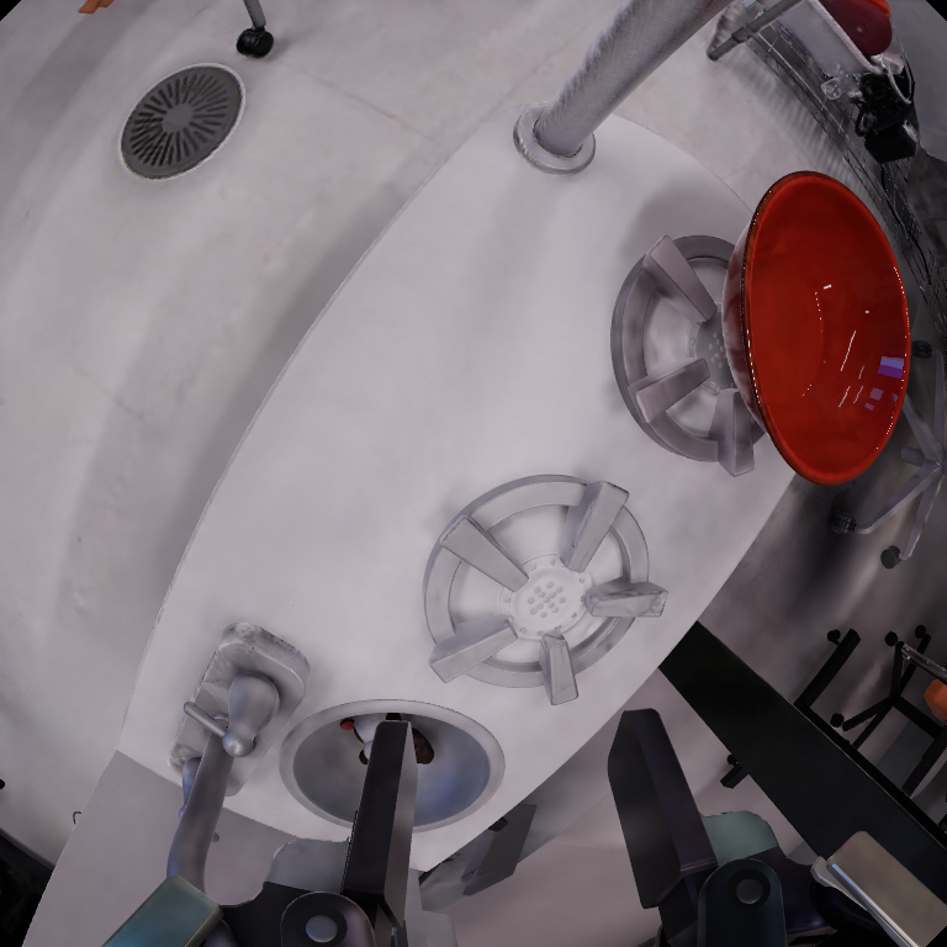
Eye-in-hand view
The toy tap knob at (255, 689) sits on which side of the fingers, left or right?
left

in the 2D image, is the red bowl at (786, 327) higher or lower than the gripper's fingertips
higher

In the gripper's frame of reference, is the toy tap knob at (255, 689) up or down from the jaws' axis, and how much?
91 mm down

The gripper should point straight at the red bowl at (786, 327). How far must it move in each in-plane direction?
172 mm to the right; 94 mm up

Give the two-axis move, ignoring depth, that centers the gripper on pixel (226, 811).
209 mm to the left; 261 mm down

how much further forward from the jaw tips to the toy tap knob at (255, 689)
about 94 mm

